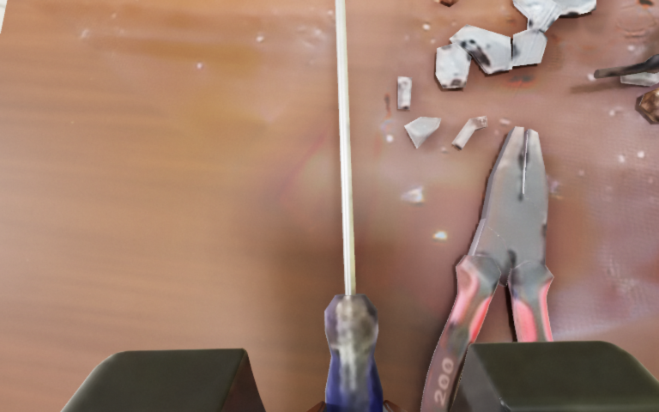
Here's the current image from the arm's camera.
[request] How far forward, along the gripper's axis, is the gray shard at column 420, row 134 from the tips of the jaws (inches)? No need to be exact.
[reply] Roughly 4 inches ahead of the tips.
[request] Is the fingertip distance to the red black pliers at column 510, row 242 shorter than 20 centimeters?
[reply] yes
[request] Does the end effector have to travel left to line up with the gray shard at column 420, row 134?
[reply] no
